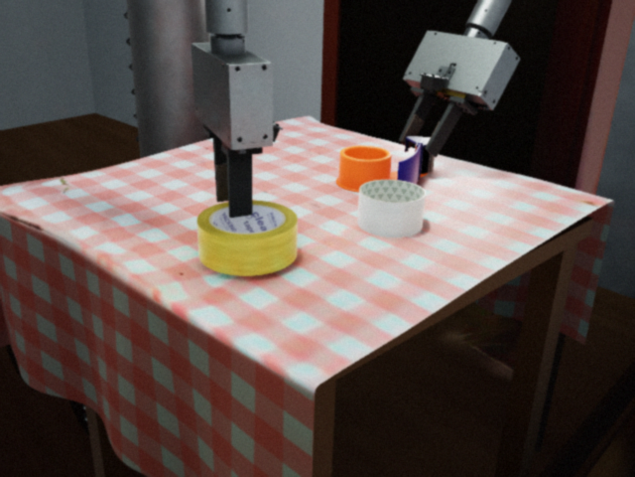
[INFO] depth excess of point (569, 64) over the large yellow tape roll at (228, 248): 69 centimetres
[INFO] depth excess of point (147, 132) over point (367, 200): 55 centimetres
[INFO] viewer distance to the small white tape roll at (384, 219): 78 centimetres
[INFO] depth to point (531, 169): 188 centimetres
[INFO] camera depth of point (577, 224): 88 centimetres
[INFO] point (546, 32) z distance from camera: 190 centimetres
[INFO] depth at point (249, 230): 77 centimetres
